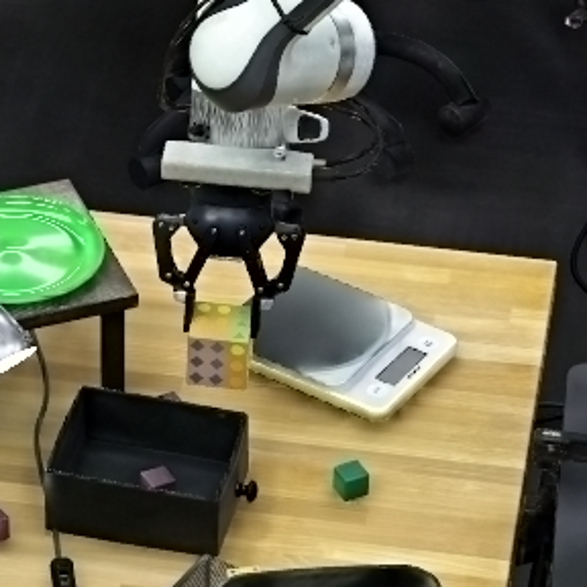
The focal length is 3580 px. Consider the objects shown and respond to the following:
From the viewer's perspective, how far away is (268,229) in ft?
10.704

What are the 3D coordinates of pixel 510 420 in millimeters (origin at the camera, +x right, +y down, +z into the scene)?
(208, 122, 3439)

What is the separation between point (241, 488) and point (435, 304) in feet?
1.272

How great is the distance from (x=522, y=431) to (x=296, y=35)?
0.552 metres

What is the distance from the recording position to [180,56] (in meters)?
5.119

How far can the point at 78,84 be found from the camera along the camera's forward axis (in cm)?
521.6

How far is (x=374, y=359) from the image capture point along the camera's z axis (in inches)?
136.73

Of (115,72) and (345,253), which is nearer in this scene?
(345,253)

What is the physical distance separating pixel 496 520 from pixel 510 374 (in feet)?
0.736

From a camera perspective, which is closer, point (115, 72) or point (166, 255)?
point (166, 255)

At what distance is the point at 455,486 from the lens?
3358 mm

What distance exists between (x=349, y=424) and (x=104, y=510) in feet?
0.956

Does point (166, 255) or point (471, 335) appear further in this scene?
point (471, 335)

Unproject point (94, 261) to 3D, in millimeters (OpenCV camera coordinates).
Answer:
(-187, -30, 3365)

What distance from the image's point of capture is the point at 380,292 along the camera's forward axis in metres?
3.602

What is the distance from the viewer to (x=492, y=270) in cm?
363.8

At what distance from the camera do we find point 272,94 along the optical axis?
10.165 ft
